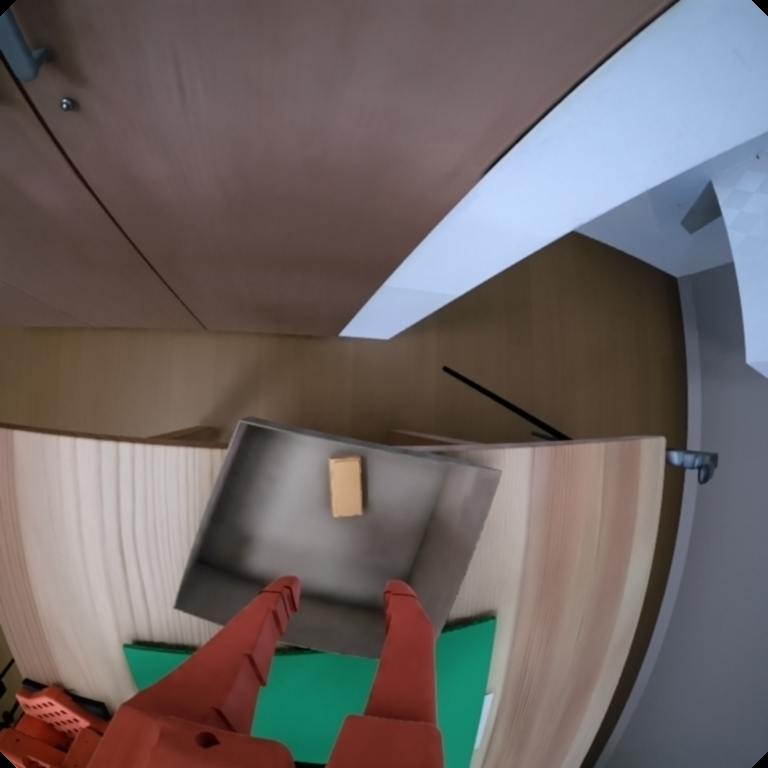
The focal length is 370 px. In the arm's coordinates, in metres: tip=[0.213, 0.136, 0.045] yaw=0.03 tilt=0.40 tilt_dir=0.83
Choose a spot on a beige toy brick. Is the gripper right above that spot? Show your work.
Beige toy brick: pixel (342, 487)
Going straight down, the gripper lands at: (317, 514)
Gap right in the picture ≈ 0.013 m
Gap up in the picture ≈ 0.018 m
Picture right, in the arm's axes = (cos(yaw), sin(yaw)) = (cos(0.03), sin(0.03)) = (1.000, 0.030)
Picture up, in the arm's axes = (-sin(yaw), cos(yaw)) = (-0.030, 1.000)
Move = gap right * picture right + gap up * picture up = 0.013 * (1.000, 0.030) + 0.018 * (-0.030, 1.000) = (0.012, 0.018) m
New position = tip + move = (0.213, 0.136) + (0.012, 0.018) = (0.225, 0.154) m
Length of the move = sqrt(0.012^2 + 0.018^2) = 0.022 m
Lined up (within 0.02 m)? 0.022 >= 0.02, so no
